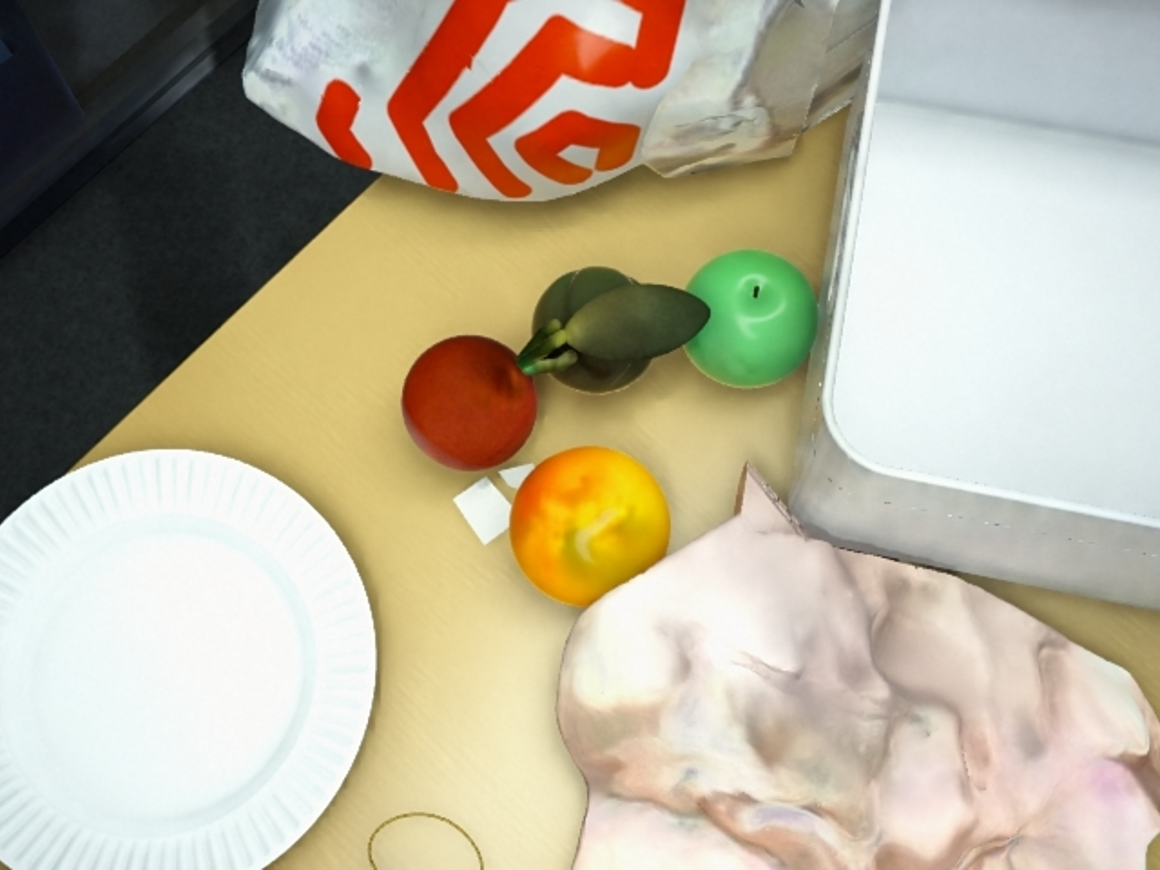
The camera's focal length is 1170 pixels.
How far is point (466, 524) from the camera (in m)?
0.65
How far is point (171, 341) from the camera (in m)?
1.76
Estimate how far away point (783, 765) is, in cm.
53.9
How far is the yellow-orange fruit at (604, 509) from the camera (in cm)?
59.9
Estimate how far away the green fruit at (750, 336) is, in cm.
62.3
